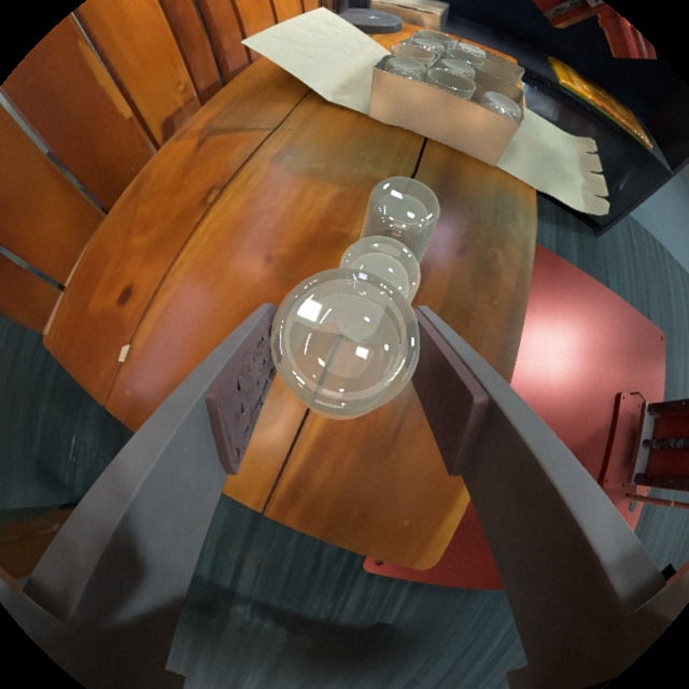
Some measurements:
distance from camera to the point at (135, 417) (centimeters): 19
the point at (453, 355) depth from viewpoint (centimeters): 6
the point at (453, 326) range from camera (centimeters): 21
